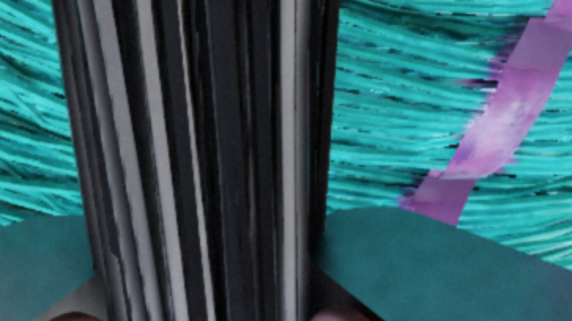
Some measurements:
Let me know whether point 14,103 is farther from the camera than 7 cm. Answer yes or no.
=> Yes
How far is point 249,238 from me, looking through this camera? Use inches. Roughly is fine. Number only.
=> 3
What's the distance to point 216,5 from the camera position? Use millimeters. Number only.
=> 67
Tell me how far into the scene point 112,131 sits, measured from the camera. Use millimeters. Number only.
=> 74
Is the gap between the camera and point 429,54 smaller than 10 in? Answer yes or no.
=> Yes
